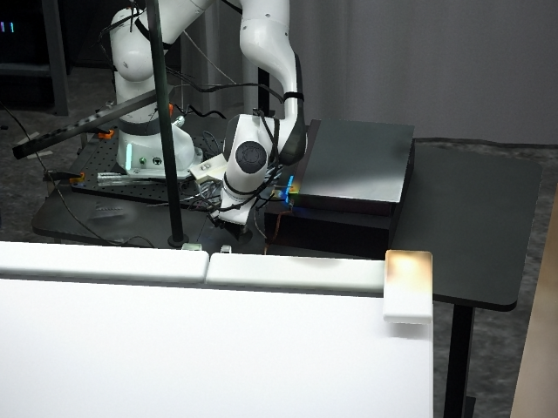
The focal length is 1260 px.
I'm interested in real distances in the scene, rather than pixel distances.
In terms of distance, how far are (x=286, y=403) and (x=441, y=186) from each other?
171.1 cm

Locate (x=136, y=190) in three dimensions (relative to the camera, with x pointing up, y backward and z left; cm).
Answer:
(4.8, -319.8, 36.2)

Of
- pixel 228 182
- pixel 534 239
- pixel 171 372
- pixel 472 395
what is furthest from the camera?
pixel 534 239

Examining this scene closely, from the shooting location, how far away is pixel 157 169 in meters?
3.209

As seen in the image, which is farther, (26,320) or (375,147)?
(375,147)

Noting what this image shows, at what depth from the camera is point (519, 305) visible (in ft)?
14.312

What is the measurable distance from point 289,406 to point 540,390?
495 millimetres

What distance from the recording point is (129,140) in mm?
3174

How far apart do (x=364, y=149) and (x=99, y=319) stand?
1493 mm

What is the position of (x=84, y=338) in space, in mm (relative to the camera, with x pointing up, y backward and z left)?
(-174, -1692, 262)

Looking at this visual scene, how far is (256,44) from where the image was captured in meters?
2.814

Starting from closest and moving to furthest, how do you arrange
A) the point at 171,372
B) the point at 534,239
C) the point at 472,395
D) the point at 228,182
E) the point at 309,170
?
1. the point at 171,372
2. the point at 228,182
3. the point at 309,170
4. the point at 472,395
5. the point at 534,239

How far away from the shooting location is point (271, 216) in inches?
117.53

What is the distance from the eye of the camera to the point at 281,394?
1599 millimetres

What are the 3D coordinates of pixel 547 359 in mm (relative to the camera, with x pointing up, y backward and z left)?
(-134, -1120, -239)

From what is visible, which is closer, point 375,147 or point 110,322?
point 110,322

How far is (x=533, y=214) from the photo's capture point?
3118 millimetres

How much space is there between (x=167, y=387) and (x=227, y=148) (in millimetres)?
1212

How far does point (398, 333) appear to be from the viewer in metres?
1.690

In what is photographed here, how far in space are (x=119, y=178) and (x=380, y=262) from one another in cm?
151.0

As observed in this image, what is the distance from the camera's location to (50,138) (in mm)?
2718

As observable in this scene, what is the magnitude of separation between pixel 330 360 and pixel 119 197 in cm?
162.8

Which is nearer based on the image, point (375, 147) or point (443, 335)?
point (375, 147)
